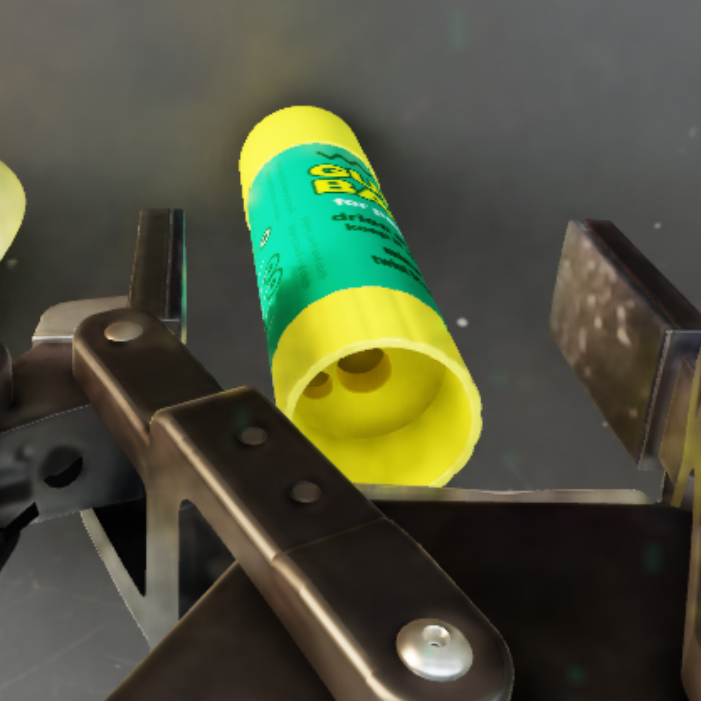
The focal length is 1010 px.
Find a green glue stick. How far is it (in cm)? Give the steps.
Position in the image: (340, 293)
Endpoints: (270, 363), (427, 287)
Apparent size = √((427 - 270)² + (363 - 287)²) = 174 px
True size ≈ 2.9 cm
Distance = focal length × true size / apparent size = 1010 × 2.9 / 174 = 16.8 cm
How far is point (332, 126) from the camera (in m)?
0.23
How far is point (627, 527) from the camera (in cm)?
9.4
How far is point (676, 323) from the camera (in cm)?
13.2
